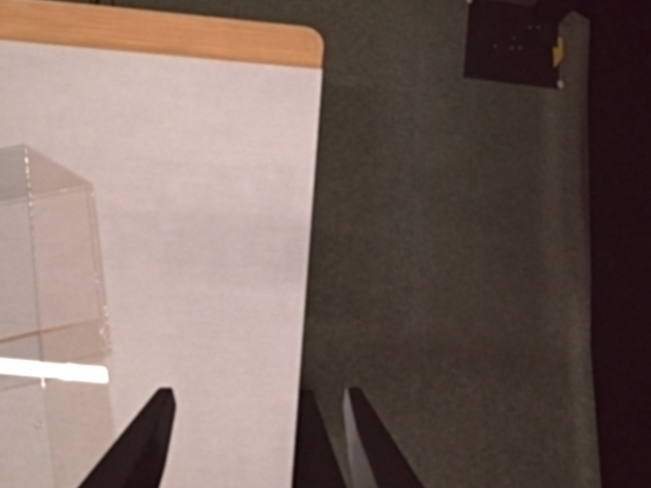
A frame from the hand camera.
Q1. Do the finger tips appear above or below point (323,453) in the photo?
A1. above

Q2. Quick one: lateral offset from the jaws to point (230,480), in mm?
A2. 45 left

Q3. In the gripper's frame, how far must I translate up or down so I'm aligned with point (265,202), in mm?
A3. 73 down

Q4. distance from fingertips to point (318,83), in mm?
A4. 393

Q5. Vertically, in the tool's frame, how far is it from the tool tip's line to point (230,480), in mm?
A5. 288 down

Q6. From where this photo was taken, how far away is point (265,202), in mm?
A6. 394

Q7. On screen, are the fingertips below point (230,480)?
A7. no

